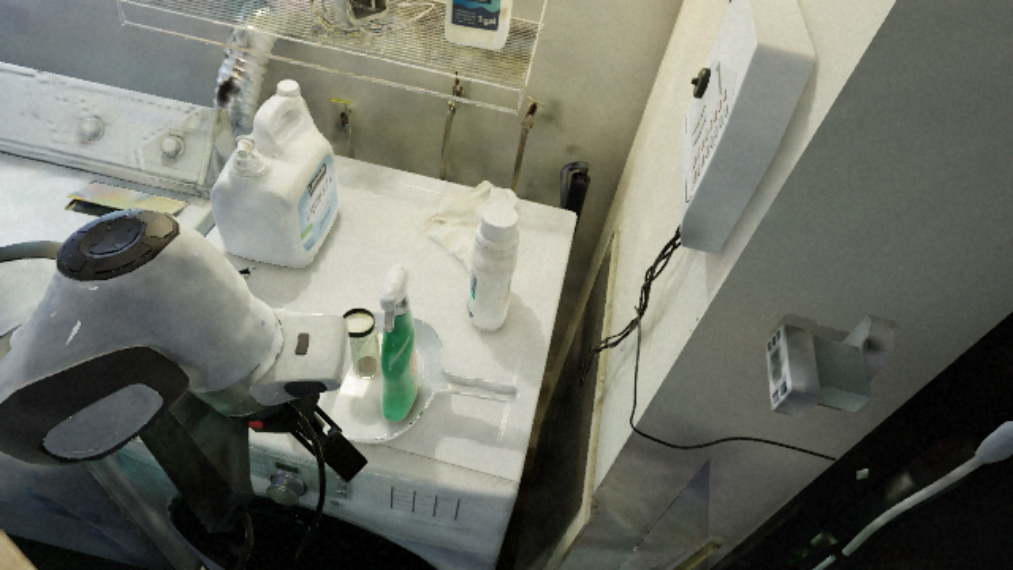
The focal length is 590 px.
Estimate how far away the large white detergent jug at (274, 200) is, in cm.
108.0
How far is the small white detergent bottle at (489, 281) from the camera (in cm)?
102.9
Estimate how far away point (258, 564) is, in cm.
109.5
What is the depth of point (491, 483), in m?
0.863
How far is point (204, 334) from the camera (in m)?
0.407
